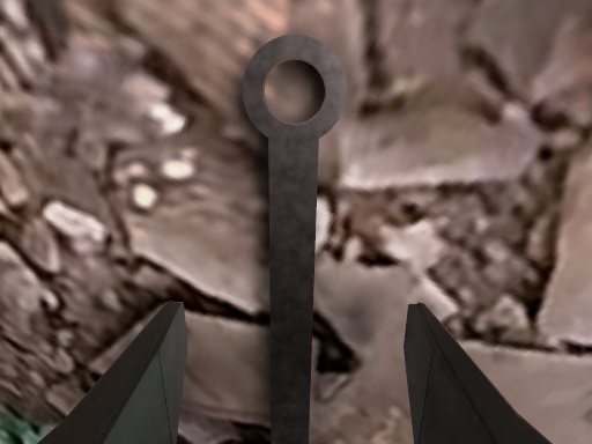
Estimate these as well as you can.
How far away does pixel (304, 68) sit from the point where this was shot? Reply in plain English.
The camera sees pixel (304, 68) at a depth of 69 millimetres.
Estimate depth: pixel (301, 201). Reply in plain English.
From where the picture was taken, pixel (301, 201) is about 71 millimetres away.
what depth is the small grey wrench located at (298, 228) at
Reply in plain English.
The small grey wrench located at (298, 228) sits 73 millimetres from the camera.
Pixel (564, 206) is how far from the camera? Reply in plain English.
In this image, the depth of pixel (564, 206) is roughly 78 millimetres.
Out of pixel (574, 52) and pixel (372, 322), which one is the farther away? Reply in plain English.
Of pixel (574, 52) and pixel (372, 322), the camera is farther from pixel (372, 322).
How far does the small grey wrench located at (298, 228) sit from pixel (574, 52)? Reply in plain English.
Between pixel (574, 52) and the small grey wrench located at (298, 228), the distance is 57 millimetres.
